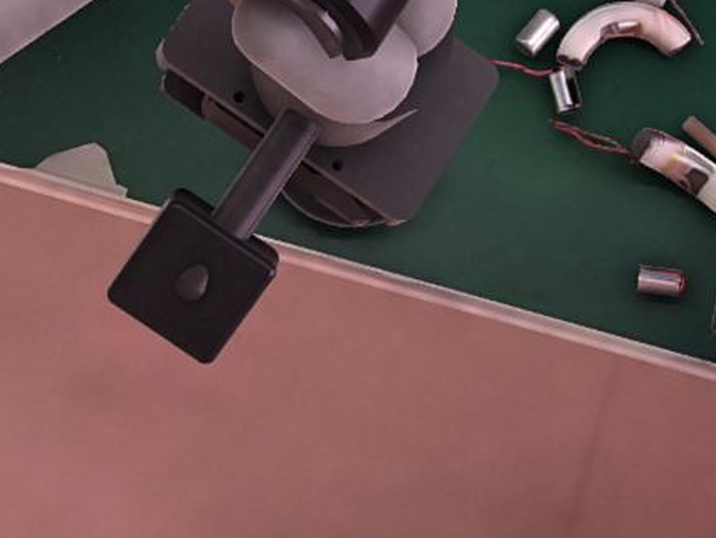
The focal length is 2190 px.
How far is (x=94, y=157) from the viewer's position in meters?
0.921

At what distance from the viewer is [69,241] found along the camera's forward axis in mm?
1672

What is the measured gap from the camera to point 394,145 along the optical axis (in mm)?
737

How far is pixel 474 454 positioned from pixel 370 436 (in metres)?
0.079

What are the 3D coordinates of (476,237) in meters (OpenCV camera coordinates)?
(0.050, -0.013, 0.919)

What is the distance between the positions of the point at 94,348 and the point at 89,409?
0.047 m

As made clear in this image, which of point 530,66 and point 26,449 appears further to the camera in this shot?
point 26,449

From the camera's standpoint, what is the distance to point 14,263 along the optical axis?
1.666m

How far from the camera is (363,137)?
718mm

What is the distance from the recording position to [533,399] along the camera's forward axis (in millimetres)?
1658

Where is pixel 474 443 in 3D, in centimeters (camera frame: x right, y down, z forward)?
(8.8, 13.1, 164.8)

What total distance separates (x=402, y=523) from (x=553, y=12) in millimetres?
751

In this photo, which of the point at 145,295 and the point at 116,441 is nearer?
the point at 145,295

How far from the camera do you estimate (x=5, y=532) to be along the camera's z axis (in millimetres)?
1617

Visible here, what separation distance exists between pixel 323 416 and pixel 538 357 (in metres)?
0.170

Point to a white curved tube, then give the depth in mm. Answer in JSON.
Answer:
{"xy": [674, 34], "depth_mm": 928}

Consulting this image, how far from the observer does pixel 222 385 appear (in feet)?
5.414

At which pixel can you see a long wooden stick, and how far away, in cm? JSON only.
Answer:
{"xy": [711, 147], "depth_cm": 92.6}
